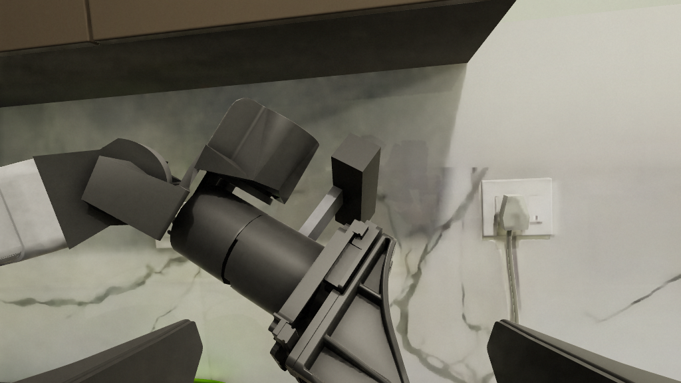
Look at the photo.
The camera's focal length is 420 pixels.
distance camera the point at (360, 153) The camera sees the point at (360, 153) at a depth of 11.5 inches.
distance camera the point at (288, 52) The camera sees the point at (288, 52) at a depth of 22.1 inches.
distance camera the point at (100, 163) The camera sees the point at (100, 163) at a depth of 9.9 inches.
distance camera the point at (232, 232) The camera sees the point at (232, 232) at a depth of 11.0 inches.
